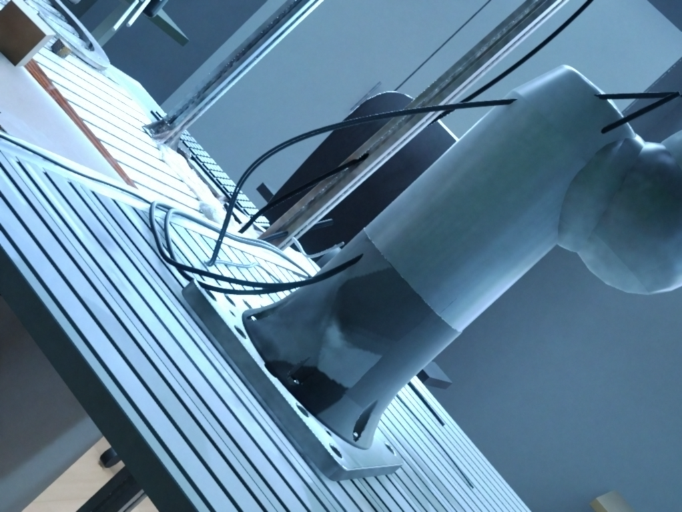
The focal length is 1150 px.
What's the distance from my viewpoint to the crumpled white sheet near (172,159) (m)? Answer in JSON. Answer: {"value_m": 1.88}
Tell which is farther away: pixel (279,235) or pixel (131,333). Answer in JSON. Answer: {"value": "pixel (279,235)"}
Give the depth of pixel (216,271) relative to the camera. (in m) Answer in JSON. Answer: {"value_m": 1.20}
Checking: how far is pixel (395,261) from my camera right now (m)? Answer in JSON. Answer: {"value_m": 1.00}
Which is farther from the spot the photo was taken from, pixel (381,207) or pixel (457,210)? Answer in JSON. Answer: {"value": "pixel (381,207)"}
